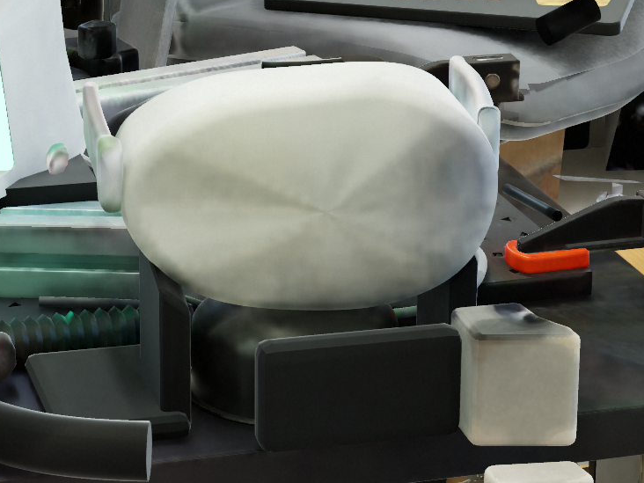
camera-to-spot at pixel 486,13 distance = 8.7 feet.
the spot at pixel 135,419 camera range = 4.1 feet.
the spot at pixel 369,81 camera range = 4.1 feet.
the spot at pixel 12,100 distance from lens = 4.6 feet.
